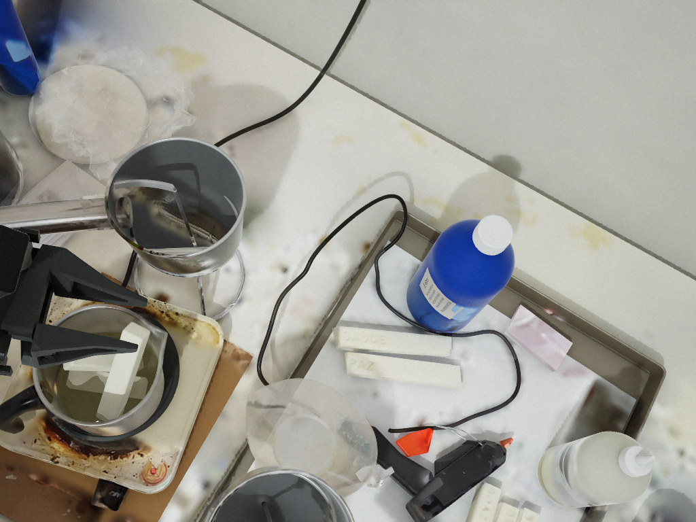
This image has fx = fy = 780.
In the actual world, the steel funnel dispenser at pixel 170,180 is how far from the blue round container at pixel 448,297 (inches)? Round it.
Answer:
13 inches
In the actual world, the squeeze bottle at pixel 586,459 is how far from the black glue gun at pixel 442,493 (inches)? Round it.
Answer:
7 inches
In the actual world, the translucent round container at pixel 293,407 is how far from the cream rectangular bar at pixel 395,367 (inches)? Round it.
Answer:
5 inches
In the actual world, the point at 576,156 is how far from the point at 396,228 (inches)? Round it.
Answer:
10 inches
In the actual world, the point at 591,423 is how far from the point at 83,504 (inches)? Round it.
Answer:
24 inches
